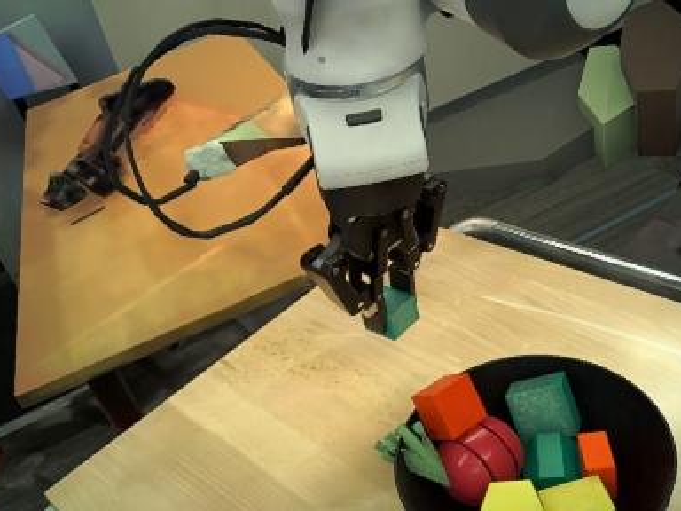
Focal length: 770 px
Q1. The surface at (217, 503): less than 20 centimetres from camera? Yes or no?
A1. No.

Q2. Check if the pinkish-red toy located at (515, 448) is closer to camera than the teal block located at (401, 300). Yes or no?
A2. Yes.

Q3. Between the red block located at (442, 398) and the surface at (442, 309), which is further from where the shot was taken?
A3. The surface at (442, 309).

